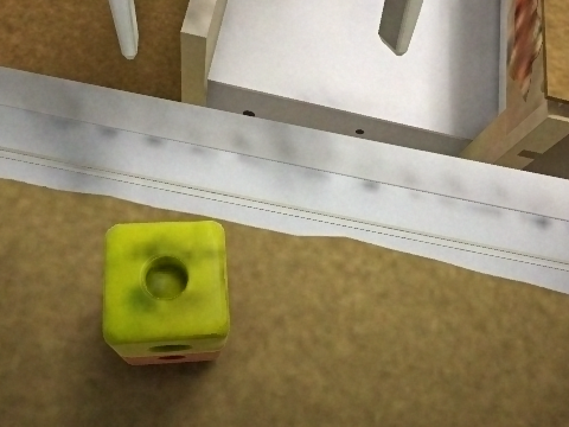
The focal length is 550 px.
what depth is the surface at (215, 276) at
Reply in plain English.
15.1 cm or so.
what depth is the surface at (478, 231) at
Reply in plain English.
24.7 cm or so.
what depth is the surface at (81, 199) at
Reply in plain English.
22.4 cm or so.
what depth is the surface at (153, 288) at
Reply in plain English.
15.6 cm or so.
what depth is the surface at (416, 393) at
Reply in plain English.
21.5 cm or so.
